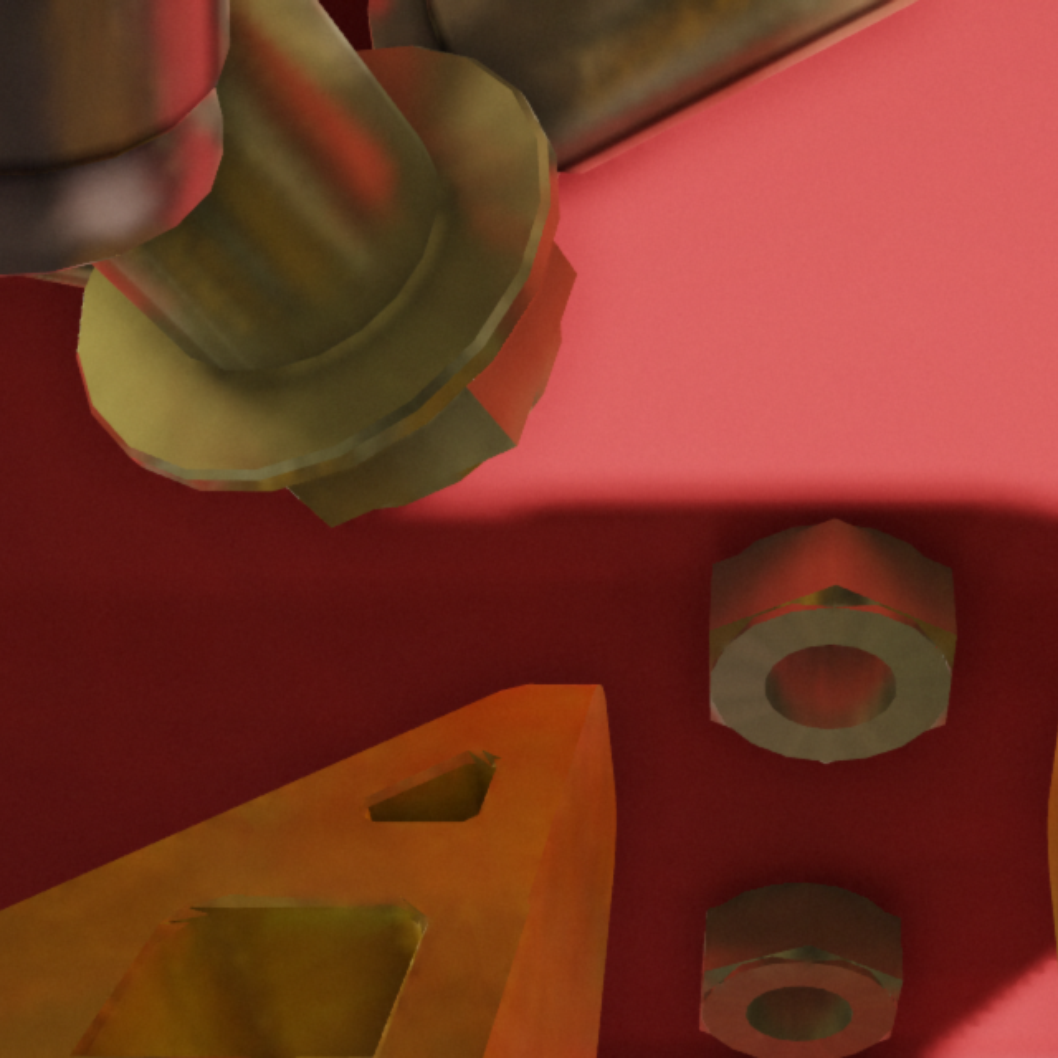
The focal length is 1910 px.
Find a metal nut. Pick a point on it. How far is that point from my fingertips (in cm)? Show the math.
Where the fingertips would meet: at (824, 747), depth: about 10.3 cm
Metal nut: at (891, 630), depth: about 10.2 cm
Ahead = object depth - fingertip depth = 10.2 - 10.3 = -0.1 cm
Right of the fingertips: about 0.4 cm
Down from the fingertips: about -0.6 cm
Distance = sqrt(ahead^2 + right^2 + down^2) = sqrt((-0.1)^2 + 0.4^2 + (-0.6)^2) = 0.7 cm
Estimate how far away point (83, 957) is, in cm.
7.6
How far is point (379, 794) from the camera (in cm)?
8.8
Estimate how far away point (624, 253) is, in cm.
9.2
